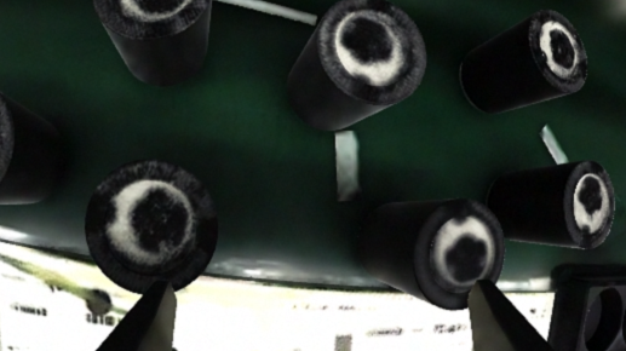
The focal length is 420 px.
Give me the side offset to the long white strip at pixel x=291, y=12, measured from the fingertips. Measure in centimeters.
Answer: left by 1.8 cm
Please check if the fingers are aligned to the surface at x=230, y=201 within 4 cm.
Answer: no
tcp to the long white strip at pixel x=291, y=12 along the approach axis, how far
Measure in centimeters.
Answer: 23.6 cm
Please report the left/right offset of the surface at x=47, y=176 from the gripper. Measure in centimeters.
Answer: left by 15.9 cm
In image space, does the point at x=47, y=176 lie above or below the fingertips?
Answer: above
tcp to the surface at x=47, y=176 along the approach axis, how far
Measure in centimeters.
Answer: 10.0 cm
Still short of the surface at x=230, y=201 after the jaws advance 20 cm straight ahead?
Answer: no
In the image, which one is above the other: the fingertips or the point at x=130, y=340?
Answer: the fingertips
